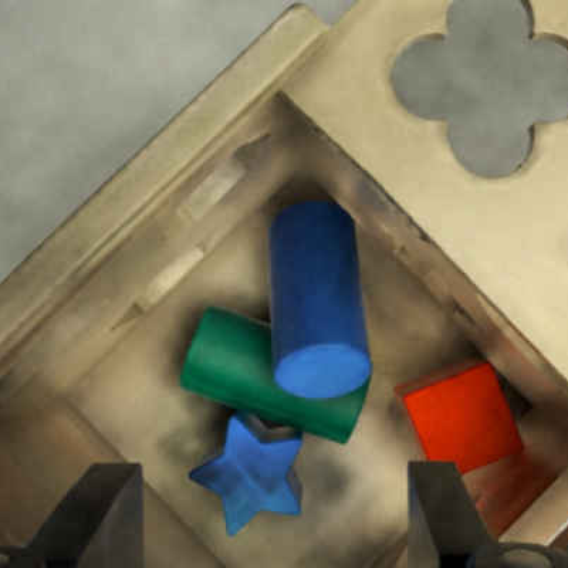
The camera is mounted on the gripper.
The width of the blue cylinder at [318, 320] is 3.0 cm.
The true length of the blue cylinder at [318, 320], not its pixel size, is 6.7 cm.
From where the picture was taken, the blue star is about 28.1 cm away.
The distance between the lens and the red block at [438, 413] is 28.2 cm.
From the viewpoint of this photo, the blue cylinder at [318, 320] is 27.0 cm away.
